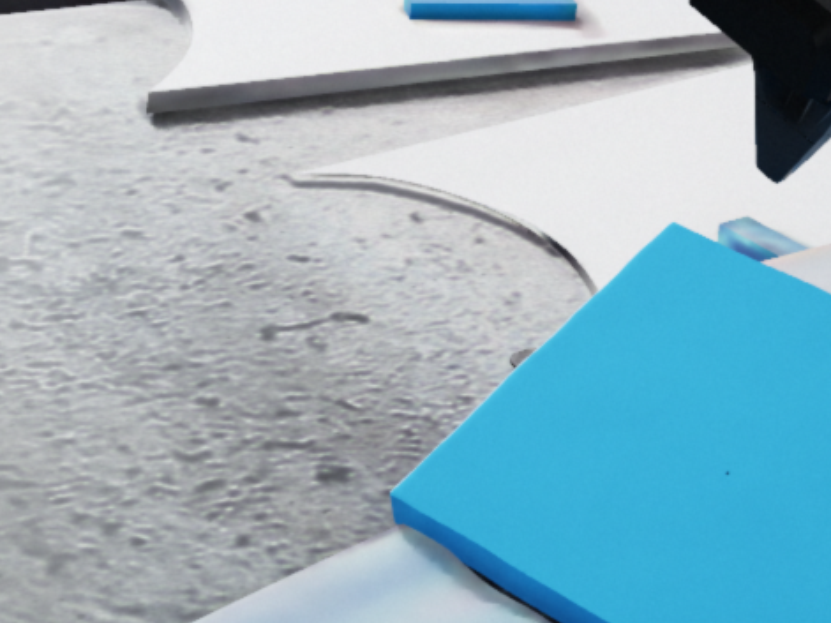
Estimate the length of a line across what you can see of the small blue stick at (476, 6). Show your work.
Physical size ≈ 10.7 cm
Edges: (404, 6), (576, 6)
Apparent size = 576 − 404 = 172 px
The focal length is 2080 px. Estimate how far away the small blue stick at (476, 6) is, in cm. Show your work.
Depth = focal length × physical size / apparent size = 2080 × 10.7 / 172 = 129.4 cm
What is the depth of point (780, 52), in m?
0.64
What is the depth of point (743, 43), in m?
0.65
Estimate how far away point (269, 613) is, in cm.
72.7
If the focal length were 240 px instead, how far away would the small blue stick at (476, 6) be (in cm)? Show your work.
Depth = focal length × physical size / apparent size = 240 × 10.7 / 172 = 14.9 cm
